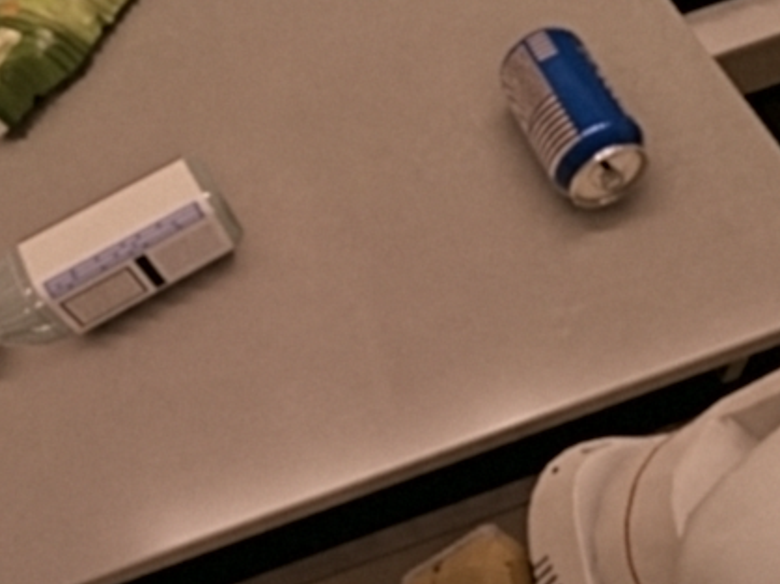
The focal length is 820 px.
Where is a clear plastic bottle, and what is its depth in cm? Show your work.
Pixel: (142, 254)
Edge pixels: (70, 214), (123, 309)
Apparent span = sqrt((123 - 70)^2 + (309 - 214)^2) = 109 px
True span ≈ 7.0 cm
Depth = focal length * true span / apparent span = 820 * 7.0 / 109 = 52.7 cm
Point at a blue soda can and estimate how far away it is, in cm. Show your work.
Pixel: (571, 94)
Edge pixels: (518, 37), (624, 195)
Apparent span = sqrt((624 - 518)^2 + (195 - 37)^2) = 190 px
True span ≈ 12.9 cm
Depth = focal length * true span / apparent span = 820 * 12.9 / 190 = 55.7 cm
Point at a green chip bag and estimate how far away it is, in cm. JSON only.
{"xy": [66, 15], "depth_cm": 68.6}
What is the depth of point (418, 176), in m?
0.587
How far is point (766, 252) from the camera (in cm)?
52.1
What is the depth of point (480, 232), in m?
0.556
